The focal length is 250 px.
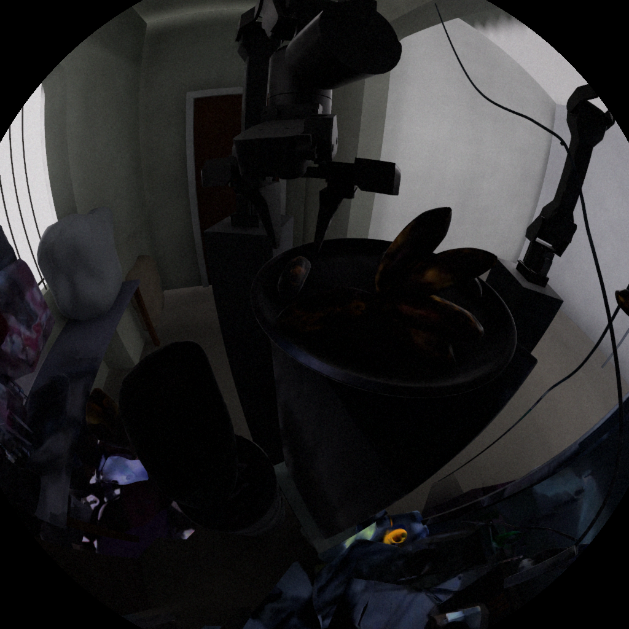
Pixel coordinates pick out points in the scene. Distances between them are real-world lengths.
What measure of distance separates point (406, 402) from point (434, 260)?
0.11 meters

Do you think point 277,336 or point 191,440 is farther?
point 191,440

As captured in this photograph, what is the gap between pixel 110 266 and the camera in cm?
112.3

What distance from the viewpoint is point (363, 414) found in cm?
17.2

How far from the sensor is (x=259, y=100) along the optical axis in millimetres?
294

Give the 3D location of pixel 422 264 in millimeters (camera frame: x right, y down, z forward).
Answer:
(82, -38, 173)

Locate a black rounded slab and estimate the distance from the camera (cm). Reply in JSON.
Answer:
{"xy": [182, 416], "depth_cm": 31.9}

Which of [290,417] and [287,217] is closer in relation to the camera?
[290,417]

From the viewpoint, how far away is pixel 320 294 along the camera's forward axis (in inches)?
7.73

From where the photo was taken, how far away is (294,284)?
0.25 meters

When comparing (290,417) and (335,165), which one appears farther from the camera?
(290,417)

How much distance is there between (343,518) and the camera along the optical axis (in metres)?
0.28

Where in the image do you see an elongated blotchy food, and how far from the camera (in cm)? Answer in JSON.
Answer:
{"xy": [297, 279], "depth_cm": 25.3}

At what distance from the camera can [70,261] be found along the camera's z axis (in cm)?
84.2

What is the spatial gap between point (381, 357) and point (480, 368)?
8.5 cm

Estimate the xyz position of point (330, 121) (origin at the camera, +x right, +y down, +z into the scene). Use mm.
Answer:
(10, -119, 120)

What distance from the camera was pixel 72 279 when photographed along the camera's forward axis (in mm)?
893

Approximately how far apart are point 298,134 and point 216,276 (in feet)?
1.31

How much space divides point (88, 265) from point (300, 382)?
1.43 meters
